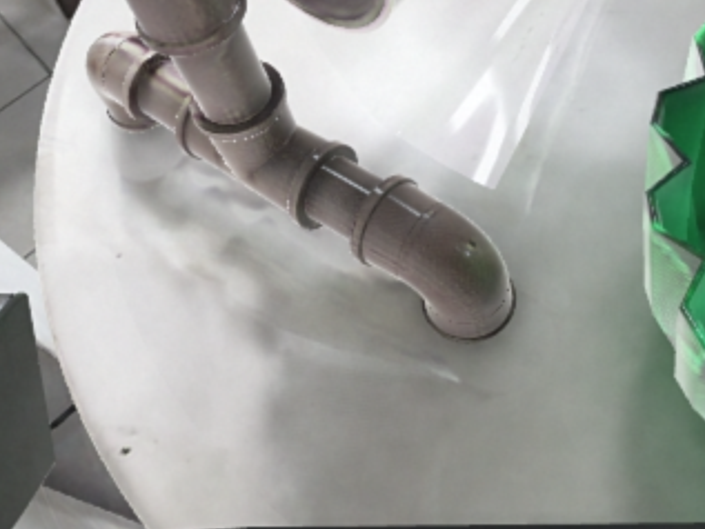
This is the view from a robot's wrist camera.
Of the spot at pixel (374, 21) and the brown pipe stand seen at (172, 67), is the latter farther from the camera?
Yes.

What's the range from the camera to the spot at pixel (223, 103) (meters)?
0.245 meters.

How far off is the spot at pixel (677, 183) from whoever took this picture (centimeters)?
17.3 centimeters.

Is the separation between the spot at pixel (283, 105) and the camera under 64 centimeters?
Yes.

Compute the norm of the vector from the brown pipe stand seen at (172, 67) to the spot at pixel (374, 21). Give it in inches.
3.9 inches.

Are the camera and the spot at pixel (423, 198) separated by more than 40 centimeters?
No.

